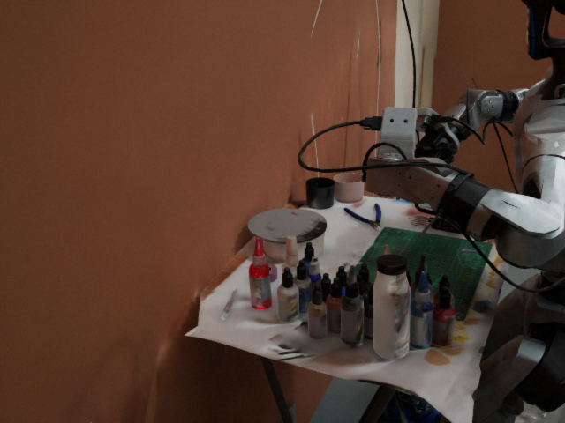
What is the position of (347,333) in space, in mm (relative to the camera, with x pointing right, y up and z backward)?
(98, -184, -985)

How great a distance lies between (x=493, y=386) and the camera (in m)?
1.063

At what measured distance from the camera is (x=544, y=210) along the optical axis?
75.6 centimetres

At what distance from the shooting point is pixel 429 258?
1.240m

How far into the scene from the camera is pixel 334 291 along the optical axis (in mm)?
1001

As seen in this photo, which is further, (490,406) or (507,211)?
(490,406)

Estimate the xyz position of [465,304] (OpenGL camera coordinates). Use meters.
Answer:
(0.303, -0.154, -1.084)

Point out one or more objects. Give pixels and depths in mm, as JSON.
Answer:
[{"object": "black cup", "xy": [325, 188], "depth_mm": 1459}, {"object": "large white bottle", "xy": [386, 345], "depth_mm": 946}]

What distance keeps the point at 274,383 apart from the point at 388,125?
519 millimetres

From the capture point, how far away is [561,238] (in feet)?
2.455

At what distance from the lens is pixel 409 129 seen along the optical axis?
0.912 m

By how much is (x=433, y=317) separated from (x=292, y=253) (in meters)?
0.251

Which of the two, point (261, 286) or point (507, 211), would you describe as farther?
point (261, 286)

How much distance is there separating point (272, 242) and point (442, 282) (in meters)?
0.353

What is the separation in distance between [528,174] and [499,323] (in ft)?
1.795

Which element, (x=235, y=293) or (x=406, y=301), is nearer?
(x=406, y=301)

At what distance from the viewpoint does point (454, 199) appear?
0.781 m

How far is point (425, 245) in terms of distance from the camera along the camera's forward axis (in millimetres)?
1292
